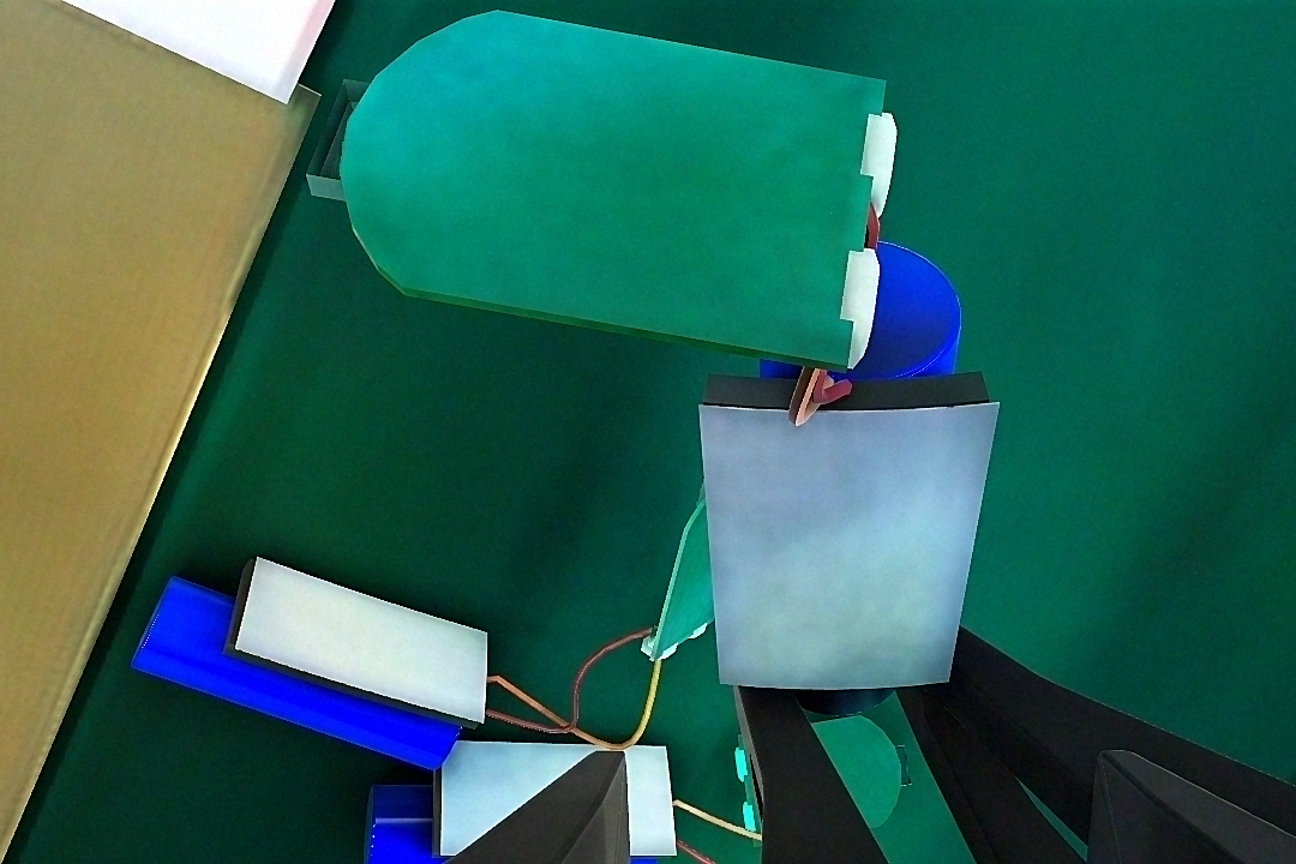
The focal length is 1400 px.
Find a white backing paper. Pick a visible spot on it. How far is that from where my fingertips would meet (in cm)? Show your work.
Where the fingertips would meet: at (859, 812), depth ≈ 12.5 cm
White backing paper: at (441, 654), depth ≈ 30.6 cm
Ahead = object depth − fingertip depth = 30.6 − 12.5 = 18.1 cm
Right of the fingertips ≈ -7.9 cm
Down from the fingertips ≈ 1.5 cm
Total distance = √(ahead² + right² + down²) = √(18.1² + (-7.9)² + 1.5²) = 19.8 cm
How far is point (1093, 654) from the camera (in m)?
0.373
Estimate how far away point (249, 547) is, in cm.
29.9
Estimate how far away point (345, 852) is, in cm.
33.3
